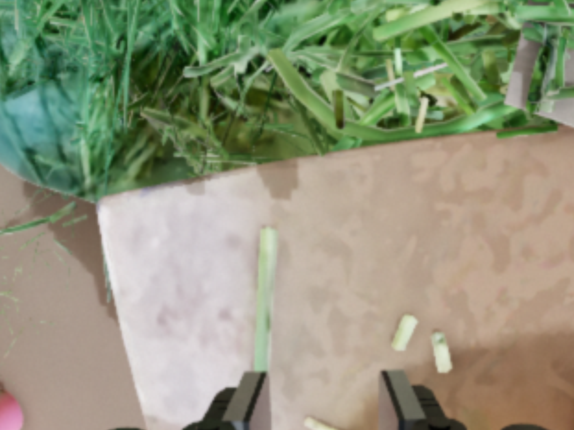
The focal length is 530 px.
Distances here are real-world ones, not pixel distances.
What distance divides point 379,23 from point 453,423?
0.765 feet

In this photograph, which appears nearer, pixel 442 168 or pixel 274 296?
pixel 442 168

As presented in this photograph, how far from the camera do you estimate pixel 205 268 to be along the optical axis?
0.26m

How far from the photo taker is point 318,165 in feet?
0.81

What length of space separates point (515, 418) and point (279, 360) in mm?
124

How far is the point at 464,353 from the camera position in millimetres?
241

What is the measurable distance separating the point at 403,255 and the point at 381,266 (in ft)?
0.04

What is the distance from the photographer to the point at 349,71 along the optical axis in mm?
271

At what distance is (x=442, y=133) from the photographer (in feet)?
0.78

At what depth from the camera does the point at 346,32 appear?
0.971 feet

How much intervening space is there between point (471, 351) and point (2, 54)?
0.62 metres

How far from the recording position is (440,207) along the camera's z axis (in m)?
0.24

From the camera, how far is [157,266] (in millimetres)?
269

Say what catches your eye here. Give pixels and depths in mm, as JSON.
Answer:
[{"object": "stray green onion leaf", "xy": [266, 242], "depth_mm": 252}]

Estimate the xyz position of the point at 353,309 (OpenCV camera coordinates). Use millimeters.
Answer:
(32, 45, 250)

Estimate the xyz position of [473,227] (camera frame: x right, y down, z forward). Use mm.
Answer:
(85, 5, 235)
